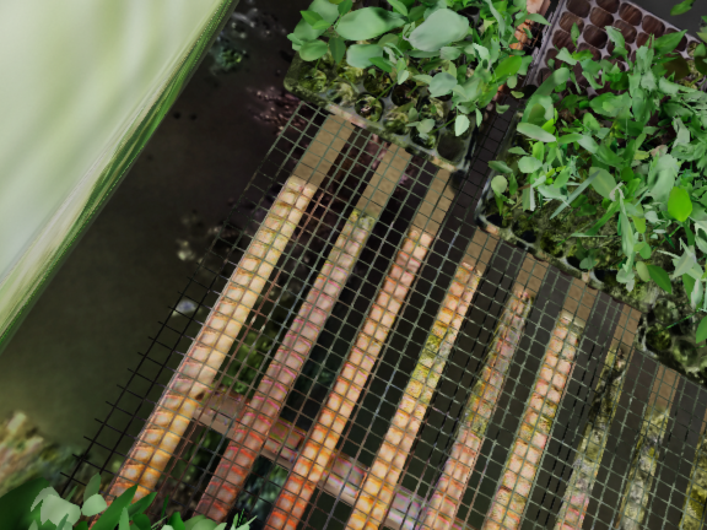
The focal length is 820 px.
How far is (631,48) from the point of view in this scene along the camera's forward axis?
131.2 cm

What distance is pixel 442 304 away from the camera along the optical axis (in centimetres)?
109.0

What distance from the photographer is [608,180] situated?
3.289ft

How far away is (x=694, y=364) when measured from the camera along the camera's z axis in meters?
1.126

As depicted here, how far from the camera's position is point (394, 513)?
3.242 ft

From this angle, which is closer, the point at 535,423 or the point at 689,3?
the point at 535,423

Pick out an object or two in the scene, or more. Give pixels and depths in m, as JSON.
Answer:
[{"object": "long greenhouse bench", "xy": [401, 504], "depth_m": 0.994}, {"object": "black planting tray", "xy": [608, 85], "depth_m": 1.279}, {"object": "green seedling", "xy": [373, 112], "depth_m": 1.111}]

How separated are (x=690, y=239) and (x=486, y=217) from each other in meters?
0.255

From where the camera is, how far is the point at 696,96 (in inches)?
44.09

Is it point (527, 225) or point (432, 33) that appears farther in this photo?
point (527, 225)

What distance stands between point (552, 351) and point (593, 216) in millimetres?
202

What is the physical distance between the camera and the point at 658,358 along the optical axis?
1.108 meters

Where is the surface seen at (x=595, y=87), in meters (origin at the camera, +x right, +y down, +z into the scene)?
(0.310, -0.227, 1.058)

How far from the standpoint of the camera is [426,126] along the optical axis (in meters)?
1.101

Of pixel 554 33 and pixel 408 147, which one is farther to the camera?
pixel 554 33

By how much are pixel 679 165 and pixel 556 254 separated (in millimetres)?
194

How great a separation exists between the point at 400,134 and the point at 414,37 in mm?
173

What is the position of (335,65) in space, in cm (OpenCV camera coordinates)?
(-2.4, -27.1, 111.9)
